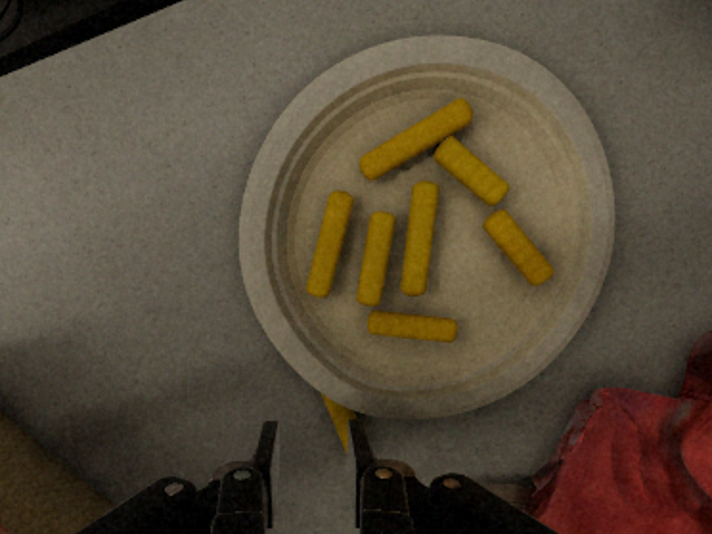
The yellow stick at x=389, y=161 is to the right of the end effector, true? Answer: Yes.
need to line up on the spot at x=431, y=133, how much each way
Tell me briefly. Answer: You'd go 0.053 meters right and 0.128 meters up.
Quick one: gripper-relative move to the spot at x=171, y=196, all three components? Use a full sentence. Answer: The move is 0.071 meters left, 0.102 meters up and 0.056 meters forward.
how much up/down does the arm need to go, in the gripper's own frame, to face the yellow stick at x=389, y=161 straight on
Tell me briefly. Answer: 0.116 meters up relative to the gripper axis.
